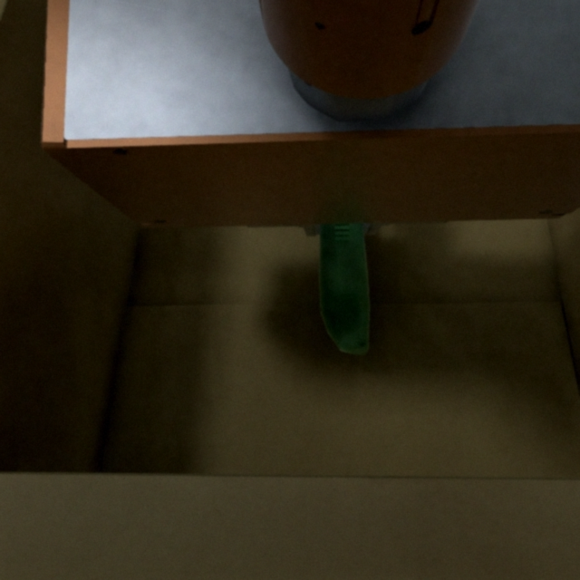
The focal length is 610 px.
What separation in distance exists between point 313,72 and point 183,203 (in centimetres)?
8.8

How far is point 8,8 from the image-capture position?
0.684 ft

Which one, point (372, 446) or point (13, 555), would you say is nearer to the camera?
point (13, 555)

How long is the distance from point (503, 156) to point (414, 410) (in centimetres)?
16.1

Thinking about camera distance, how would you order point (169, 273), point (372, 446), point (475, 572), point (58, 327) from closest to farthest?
point (475, 572) < point (58, 327) < point (372, 446) < point (169, 273)

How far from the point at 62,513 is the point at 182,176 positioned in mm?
92

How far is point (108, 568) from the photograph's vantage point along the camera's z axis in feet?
0.32

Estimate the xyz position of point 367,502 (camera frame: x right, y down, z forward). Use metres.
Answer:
(0.015, 0.042, 0.120)

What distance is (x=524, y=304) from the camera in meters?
0.31

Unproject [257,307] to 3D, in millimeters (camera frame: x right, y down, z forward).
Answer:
(-17, 9, 318)

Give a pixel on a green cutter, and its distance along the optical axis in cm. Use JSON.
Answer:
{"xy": [352, 311], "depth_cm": 27.3}

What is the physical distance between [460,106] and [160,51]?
7.4cm

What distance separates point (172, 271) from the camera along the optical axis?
33.5 centimetres

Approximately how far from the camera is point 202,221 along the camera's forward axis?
21.9cm

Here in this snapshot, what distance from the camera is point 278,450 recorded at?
0.28 metres

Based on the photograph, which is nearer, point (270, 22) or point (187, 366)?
point (270, 22)

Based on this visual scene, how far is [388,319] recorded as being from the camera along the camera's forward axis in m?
0.31

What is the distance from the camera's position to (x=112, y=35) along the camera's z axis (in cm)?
15.0
